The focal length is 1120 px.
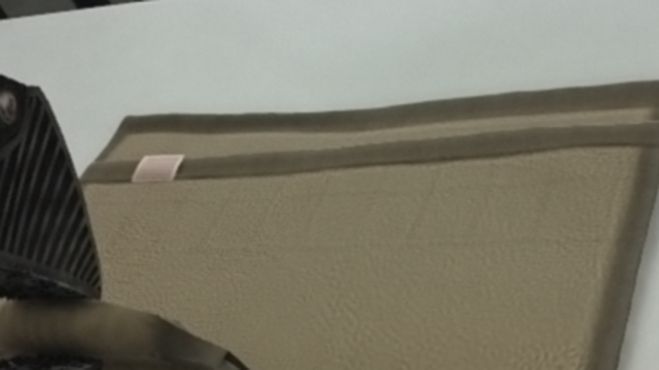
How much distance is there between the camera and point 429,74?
57.1 cm

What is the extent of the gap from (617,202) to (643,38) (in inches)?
4.60

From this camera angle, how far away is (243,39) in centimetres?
68.6

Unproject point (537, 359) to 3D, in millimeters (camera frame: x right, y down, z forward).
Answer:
(74, 62, 395)

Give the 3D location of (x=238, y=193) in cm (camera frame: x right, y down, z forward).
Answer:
(-4.4, 0.4, 55.4)

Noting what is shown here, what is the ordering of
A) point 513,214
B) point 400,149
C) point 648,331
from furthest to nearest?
point 400,149 > point 513,214 > point 648,331

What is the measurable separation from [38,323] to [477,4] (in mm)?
446

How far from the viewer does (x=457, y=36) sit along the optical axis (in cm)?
58.6

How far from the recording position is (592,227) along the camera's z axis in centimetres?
43.0

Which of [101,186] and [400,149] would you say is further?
[101,186]

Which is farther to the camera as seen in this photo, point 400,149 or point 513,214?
point 400,149

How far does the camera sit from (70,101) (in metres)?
0.722

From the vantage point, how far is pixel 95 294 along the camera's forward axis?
7.80 inches

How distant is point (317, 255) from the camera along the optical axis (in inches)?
19.31

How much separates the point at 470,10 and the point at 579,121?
0.138 metres

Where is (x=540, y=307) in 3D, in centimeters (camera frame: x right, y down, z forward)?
(7.8, 4.5, 41.2)

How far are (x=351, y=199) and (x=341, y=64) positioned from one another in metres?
0.128

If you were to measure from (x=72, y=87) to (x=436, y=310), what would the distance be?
38.5 centimetres

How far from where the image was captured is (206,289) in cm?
50.6

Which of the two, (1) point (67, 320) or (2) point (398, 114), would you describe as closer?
(1) point (67, 320)

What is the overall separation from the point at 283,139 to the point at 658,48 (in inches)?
7.52

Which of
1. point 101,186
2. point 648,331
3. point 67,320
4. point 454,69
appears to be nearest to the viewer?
point 67,320

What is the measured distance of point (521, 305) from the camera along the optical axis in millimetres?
416
